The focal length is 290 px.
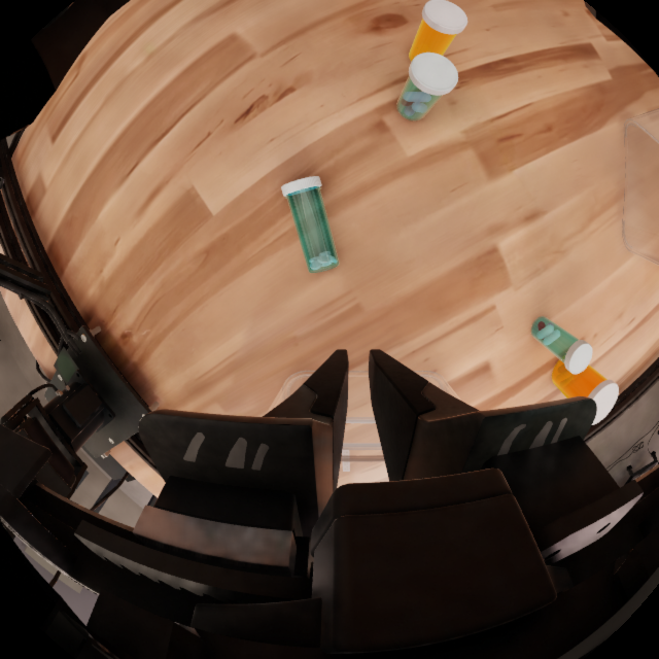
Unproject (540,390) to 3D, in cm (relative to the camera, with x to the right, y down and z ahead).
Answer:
(21.9, 6.4, 23.7)

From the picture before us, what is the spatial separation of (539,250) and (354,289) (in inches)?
6.31

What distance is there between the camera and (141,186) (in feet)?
0.608

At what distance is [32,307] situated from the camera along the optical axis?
22.0 cm

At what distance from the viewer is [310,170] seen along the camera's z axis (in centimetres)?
18.0

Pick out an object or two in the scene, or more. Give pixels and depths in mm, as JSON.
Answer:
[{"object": "teal medicine bottle", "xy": [318, 256], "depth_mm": 181}]

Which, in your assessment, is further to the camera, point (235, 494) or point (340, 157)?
point (340, 157)

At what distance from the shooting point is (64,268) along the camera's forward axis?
216 millimetres

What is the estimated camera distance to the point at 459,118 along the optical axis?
6.09 inches

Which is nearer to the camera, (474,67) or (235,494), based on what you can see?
(235,494)

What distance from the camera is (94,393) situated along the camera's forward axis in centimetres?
21.5

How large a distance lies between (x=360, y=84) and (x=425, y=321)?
188 millimetres

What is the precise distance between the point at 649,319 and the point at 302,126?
0.436 metres

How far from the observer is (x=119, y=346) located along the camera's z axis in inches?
9.73

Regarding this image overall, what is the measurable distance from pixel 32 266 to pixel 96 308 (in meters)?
0.113

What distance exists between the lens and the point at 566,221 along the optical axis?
174 millimetres

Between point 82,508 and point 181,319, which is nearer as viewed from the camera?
point 82,508

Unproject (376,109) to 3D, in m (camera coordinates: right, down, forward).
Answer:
(0.033, -0.155, 0.159)
